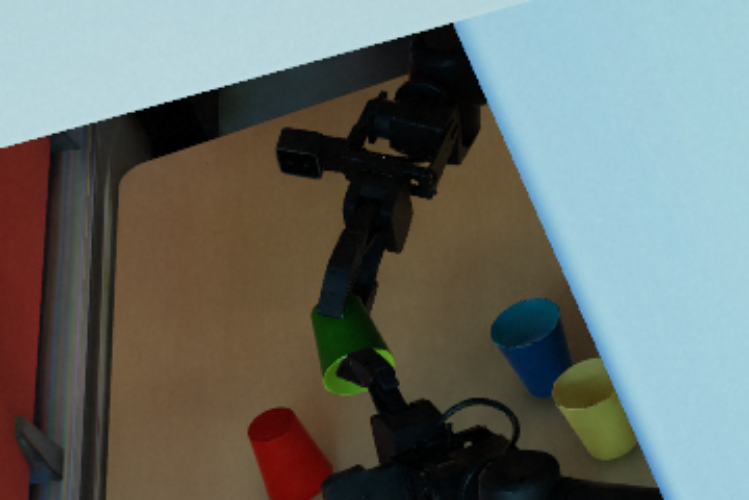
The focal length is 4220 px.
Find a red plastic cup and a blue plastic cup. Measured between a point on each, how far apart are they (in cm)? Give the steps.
Red plastic cup: pixel (286, 453), depth ≈ 442.0 cm
Blue plastic cup: pixel (525, 348), depth ≈ 436.3 cm
Offset in the image plane ≈ 26.9 cm
Depth offset = 442.0 - 436.3 = 5.7 cm
Distance = √(offset in the image plane² + depth offset²) = √(26.9² + 5.7²) = 27.5 cm
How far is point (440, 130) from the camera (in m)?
4.38
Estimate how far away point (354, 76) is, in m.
5.61
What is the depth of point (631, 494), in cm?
380.5
